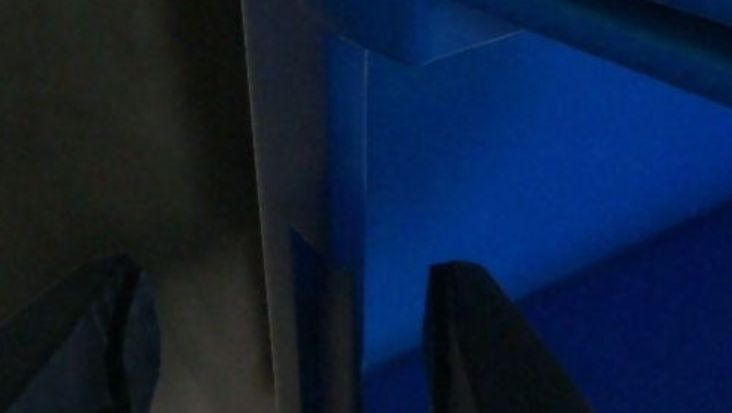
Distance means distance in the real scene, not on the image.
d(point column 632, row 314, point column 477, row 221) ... 3.6 cm
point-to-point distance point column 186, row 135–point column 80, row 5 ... 2.1 cm
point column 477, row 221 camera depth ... 14.1 cm
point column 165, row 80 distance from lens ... 10.3 cm
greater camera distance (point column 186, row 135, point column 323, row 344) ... point column 186, row 135
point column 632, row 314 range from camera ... 15.6 cm
